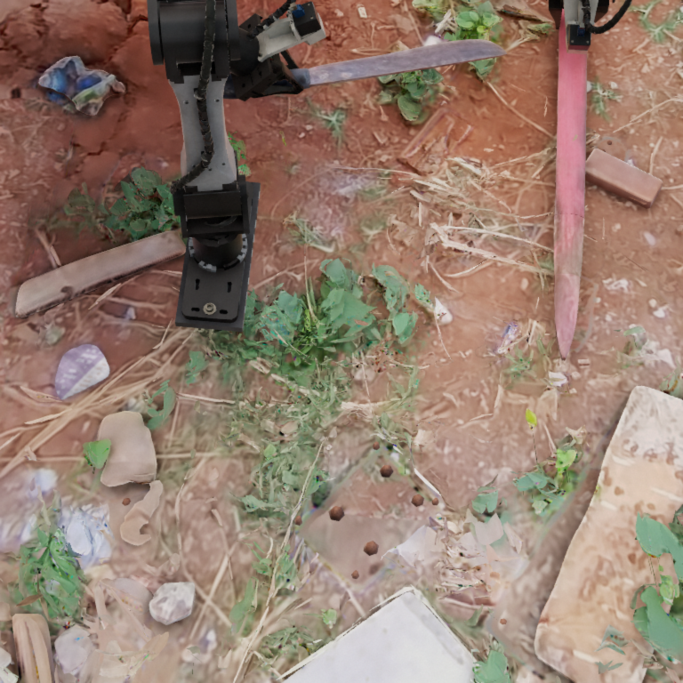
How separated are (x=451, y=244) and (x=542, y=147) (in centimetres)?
22.2

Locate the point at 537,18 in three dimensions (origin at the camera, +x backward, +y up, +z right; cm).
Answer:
(-199.3, 48.9, 29.7)

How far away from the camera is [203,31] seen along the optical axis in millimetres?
1330

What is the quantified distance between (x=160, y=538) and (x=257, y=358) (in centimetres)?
26.8

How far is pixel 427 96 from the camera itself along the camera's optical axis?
1.941m

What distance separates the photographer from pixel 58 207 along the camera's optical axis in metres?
1.853

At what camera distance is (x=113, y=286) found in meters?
1.806

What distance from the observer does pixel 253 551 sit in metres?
1.628

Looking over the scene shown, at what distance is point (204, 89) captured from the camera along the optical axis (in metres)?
1.366

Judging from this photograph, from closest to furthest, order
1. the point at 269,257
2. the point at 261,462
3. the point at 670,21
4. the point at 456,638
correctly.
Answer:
1. the point at 456,638
2. the point at 261,462
3. the point at 269,257
4. the point at 670,21

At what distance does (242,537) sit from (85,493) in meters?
0.215

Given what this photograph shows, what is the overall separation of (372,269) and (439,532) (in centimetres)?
37.5

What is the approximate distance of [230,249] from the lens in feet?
5.325

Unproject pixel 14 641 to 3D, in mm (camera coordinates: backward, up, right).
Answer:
(-1613, -368, -400)

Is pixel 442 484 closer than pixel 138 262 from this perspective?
Yes

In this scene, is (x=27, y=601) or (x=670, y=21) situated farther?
(x=670, y=21)

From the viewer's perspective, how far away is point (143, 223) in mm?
1818
